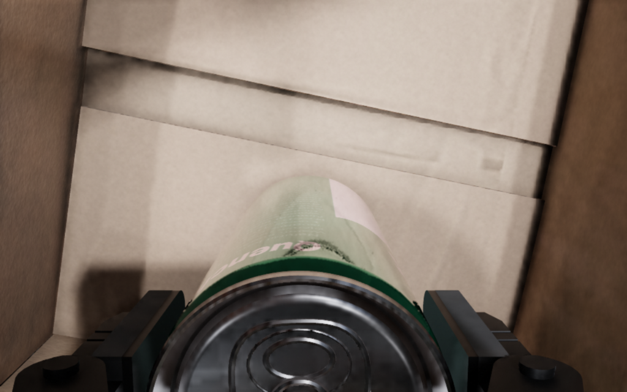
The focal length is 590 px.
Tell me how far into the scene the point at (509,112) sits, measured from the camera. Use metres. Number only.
0.225
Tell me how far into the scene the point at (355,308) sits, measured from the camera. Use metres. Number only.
0.098
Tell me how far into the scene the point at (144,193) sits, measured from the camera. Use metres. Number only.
0.222
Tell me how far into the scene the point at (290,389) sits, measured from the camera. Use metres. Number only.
0.099
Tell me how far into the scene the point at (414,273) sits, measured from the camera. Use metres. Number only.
0.233
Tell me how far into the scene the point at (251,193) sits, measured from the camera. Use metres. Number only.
0.224
